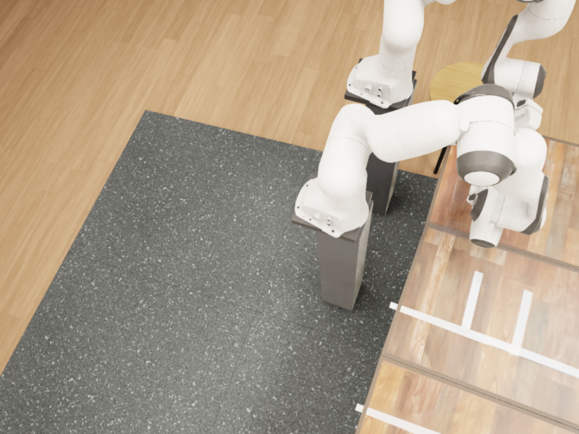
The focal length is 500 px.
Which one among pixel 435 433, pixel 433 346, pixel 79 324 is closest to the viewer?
pixel 435 433

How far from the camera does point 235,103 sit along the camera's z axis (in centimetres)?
282.0

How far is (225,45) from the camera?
3.014 meters

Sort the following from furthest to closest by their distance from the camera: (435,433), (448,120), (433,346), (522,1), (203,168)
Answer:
1. (203,168)
2. (433,346)
3. (435,433)
4. (522,1)
5. (448,120)

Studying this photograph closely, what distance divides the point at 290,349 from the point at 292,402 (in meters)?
0.216

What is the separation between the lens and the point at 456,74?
87.53 inches

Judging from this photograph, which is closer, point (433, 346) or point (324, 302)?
point (433, 346)

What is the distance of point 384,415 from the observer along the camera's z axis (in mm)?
1408

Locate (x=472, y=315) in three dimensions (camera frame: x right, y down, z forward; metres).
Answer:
(0.548, 0.294, 1.507)

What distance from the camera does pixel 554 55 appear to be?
277.5cm

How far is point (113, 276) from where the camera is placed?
2.415m

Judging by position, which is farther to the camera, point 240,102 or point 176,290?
point 240,102

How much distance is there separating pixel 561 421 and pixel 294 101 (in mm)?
1993

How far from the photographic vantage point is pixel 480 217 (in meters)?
1.366

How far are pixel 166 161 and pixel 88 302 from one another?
818mm

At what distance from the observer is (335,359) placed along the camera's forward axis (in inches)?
85.13

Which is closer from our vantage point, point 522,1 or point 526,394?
point 522,1

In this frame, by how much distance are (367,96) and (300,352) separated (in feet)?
3.709

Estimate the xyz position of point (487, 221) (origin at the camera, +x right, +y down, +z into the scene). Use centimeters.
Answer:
(53.6, 1.3, 136.2)

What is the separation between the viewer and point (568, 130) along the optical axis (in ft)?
8.415

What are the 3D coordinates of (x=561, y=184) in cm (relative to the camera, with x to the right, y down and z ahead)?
(89.9, -10.8, 166.6)

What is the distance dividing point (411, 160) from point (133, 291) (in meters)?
1.515

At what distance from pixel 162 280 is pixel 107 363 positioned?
0.437m
